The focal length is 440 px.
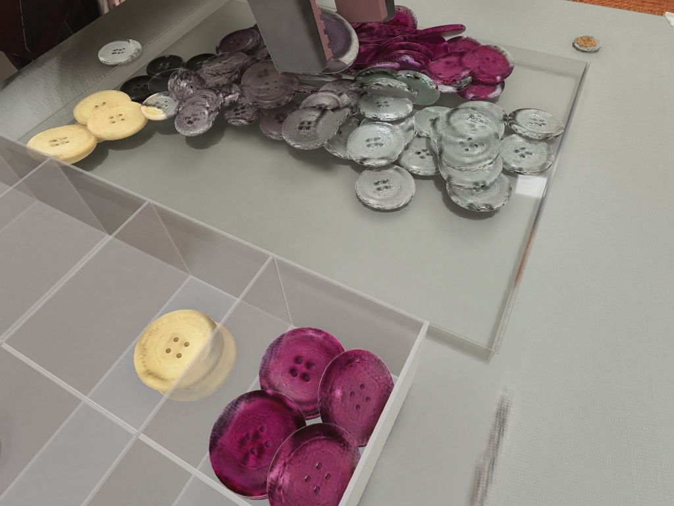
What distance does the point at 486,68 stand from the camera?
23.5 centimetres

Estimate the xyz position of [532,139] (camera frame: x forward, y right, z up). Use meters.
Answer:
(0.213, 0.094, 0.055)

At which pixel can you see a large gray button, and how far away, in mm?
[379,192], 197 mm

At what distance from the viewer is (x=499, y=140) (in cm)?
19.2

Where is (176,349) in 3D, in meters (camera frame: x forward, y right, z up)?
(0.153, -0.055, -0.033)

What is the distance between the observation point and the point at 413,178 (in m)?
0.201

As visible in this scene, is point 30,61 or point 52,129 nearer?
point 52,129

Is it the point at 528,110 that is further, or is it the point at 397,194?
the point at 528,110

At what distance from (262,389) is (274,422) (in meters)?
0.010

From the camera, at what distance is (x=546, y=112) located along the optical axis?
224 mm

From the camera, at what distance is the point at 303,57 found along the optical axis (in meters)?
0.133

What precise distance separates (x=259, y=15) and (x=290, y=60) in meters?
0.015

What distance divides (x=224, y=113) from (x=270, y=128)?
1.06 inches

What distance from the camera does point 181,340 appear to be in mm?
155

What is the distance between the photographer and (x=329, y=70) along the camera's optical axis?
149mm

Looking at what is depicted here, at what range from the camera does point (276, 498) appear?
0.116 meters

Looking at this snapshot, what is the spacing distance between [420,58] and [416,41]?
0.098 feet

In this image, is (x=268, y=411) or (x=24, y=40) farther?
(x=24, y=40)
